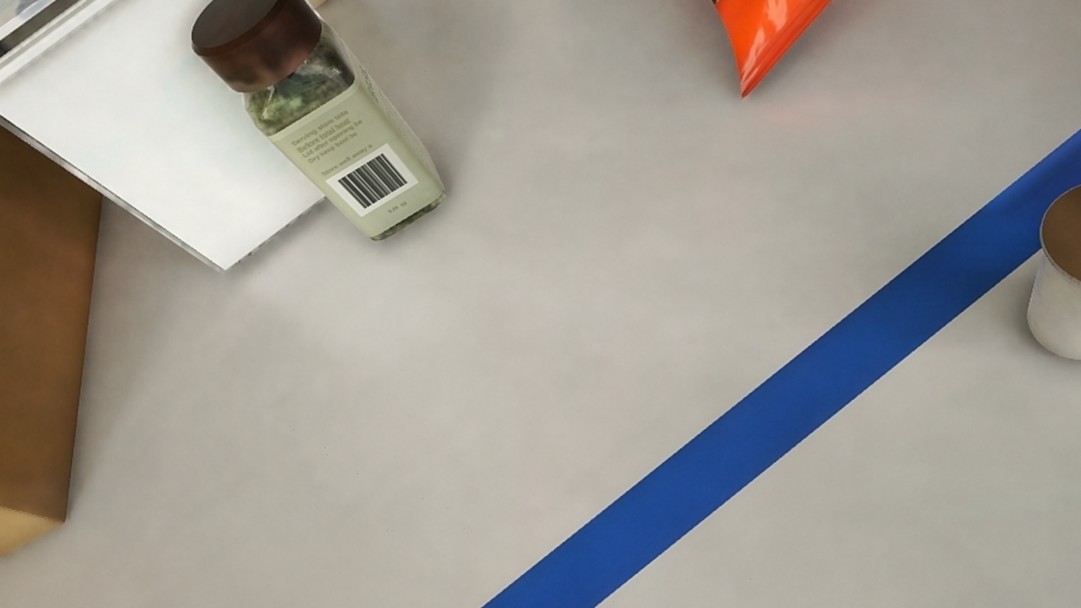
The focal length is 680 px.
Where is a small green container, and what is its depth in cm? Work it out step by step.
Position in the image: (343, 115)
Endpoints: (290, 73), (422, 216)
Size in pixels = √((422 − 290)² + (216 − 73)²) = 195 px
Real size ≈ 8.4 cm
Distance from the camera = focal length × real size ÷ size in pixels = 680 × 8.4 ÷ 195 = 29.3 cm
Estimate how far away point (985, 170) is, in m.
0.239
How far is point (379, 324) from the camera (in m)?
0.303
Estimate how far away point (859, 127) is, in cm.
26.6
